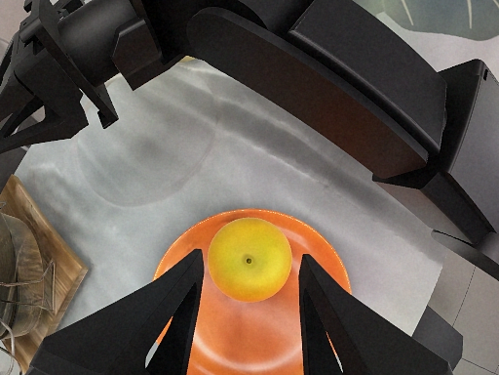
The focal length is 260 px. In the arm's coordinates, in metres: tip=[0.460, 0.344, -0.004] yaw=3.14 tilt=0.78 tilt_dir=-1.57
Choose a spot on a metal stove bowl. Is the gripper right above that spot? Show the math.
Metal stove bowl: at (26, 252)
Where the gripper would land: (253, 263)
Error right in the picture ≈ -0.251 m
Error up in the picture ≈ -0.022 m (measured in the arm's xy plane; from this camera angle, the point appears above the landing spot)
Picture right, in the arm's axes = (cos(yaw), sin(yaw)) = (cos(3.14), sin(3.14)) = (-1.000, 0.002)
Picture up, in the arm's axes = (-sin(yaw), cos(yaw)) = (-0.002, -1.000)
Move = error right × picture right + error up × picture up = -0.251 × (-1.000, 0.002) + (-0.022) × (-0.002, -1.000) = (0.251, 0.021) m
Target = tip + move = (0.460, 0.344) + (0.251, 0.021) = (0.711, 0.365) m
Distance to move = √(0.251² + 0.021²) = 0.252 m
Lined up (within 0.02 m)? 0.252 ≥ 0.02, so no
